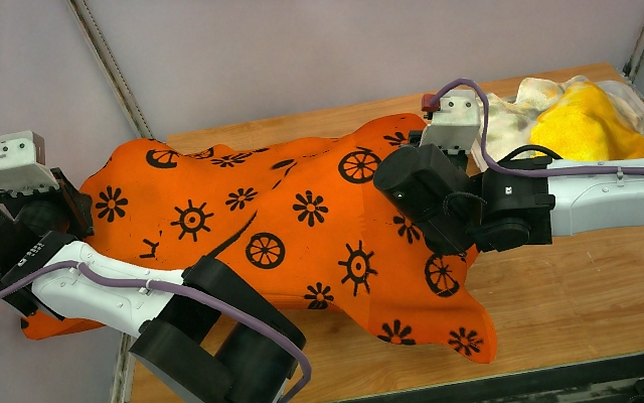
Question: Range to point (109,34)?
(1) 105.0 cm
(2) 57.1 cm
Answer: 1

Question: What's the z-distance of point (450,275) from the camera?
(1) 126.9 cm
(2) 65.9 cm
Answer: 2

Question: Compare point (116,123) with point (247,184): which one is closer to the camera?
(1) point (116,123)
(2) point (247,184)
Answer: 2

